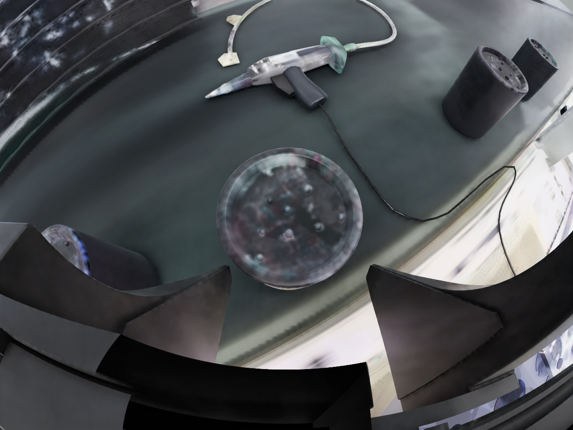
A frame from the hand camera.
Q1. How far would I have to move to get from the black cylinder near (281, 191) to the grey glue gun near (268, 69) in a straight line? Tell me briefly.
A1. Around 0.189 m, point to point.

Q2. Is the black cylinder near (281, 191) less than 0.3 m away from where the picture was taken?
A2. yes

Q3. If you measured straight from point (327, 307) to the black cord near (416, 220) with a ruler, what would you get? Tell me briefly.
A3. It's about 0.115 m.

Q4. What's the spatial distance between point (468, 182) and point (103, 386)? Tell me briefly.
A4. The distance is about 0.315 m.

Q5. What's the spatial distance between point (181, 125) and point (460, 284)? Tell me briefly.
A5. roughly 0.281 m

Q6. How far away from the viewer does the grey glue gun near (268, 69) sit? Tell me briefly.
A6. Roughly 0.252 m.

